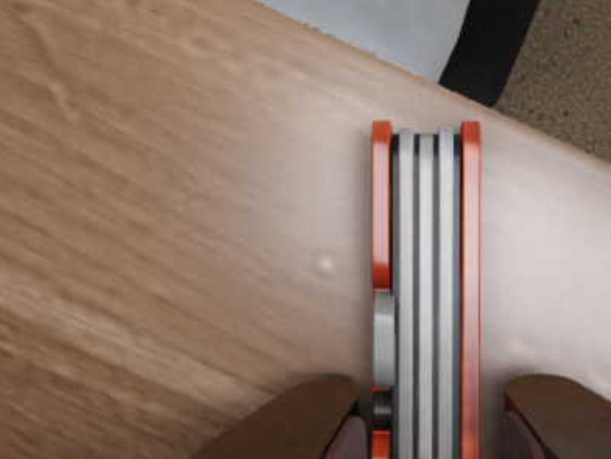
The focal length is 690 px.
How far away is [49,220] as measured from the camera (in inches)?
9.02

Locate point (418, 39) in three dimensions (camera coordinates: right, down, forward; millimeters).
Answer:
(101, -167, 616)

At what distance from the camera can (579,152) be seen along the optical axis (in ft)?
0.66

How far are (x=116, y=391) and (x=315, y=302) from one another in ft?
0.22

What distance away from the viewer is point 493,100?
84.6 cm

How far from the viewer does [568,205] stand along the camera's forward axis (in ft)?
0.66

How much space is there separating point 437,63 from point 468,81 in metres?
0.19

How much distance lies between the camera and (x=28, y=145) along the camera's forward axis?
0.23 metres

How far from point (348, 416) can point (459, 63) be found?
75.3 cm

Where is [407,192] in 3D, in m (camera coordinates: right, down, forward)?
(0.028, -0.010, 0.189)

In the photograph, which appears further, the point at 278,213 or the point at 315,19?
the point at 315,19

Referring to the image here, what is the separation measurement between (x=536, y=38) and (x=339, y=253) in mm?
1013

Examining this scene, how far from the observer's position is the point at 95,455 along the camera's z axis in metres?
0.22

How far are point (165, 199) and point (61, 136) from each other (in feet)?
0.12

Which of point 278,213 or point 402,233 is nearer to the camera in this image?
point 402,233

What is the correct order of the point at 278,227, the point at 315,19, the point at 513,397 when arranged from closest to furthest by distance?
the point at 513,397 → the point at 278,227 → the point at 315,19

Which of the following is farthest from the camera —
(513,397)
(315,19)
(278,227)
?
(315,19)

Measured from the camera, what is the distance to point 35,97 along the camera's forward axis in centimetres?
23.2

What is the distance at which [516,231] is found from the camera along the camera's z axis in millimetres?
204

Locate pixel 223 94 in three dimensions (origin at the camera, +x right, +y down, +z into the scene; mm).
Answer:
(-24, -41, 222)

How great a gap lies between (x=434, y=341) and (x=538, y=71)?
101.5cm

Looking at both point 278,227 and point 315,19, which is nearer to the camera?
point 278,227

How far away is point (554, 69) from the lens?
3.592ft
